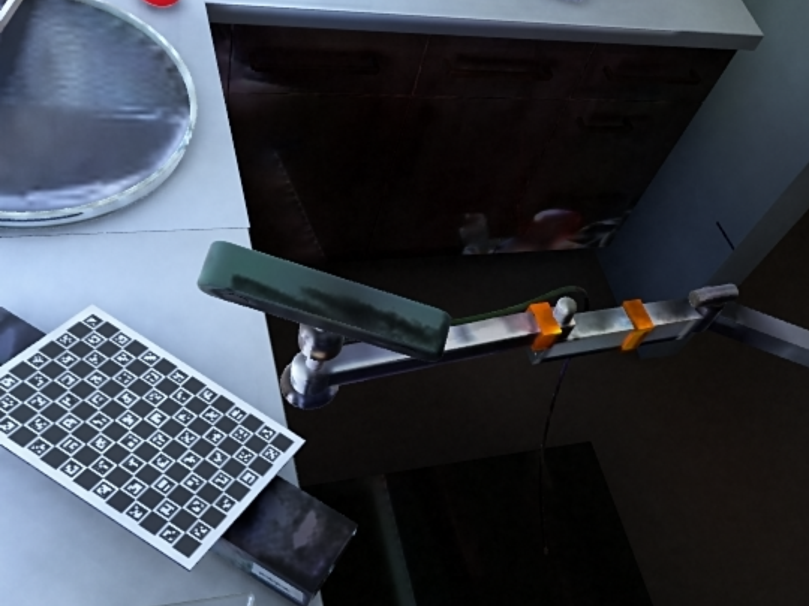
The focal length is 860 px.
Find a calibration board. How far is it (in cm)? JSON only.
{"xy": [114, 416], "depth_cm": 90.7}
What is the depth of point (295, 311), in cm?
58.2
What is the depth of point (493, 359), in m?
2.26
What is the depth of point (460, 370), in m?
2.22
